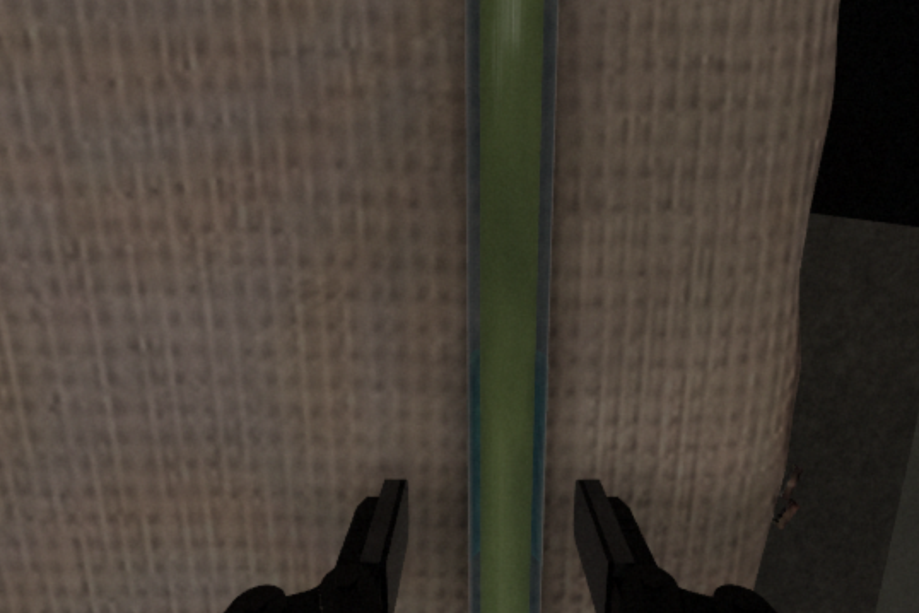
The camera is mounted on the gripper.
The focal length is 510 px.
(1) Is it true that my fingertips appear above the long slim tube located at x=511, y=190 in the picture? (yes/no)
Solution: no
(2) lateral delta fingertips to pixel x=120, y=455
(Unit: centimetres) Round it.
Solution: left: 14 centimetres
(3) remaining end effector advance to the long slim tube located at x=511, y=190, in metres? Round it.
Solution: 0.01 metres
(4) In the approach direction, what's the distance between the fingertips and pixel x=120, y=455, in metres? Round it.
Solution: 0.04 metres
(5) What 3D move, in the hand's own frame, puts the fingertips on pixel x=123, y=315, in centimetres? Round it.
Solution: left: 13 centimetres, up: 5 centimetres, forward: 4 centimetres
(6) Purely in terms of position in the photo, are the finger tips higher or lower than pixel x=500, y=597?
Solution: higher
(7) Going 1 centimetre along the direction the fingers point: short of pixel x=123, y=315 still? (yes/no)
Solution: yes
